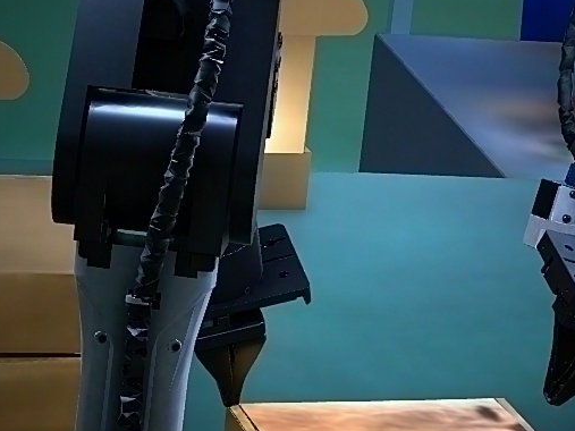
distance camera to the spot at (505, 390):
2.08 metres
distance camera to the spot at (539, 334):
2.21 metres
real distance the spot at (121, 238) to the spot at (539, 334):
1.02 metres
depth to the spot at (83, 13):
1.22 metres
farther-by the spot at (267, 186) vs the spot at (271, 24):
1.23 metres
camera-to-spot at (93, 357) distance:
1.21 metres
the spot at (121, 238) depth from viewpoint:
1.23 metres
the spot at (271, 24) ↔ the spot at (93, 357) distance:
0.17 metres
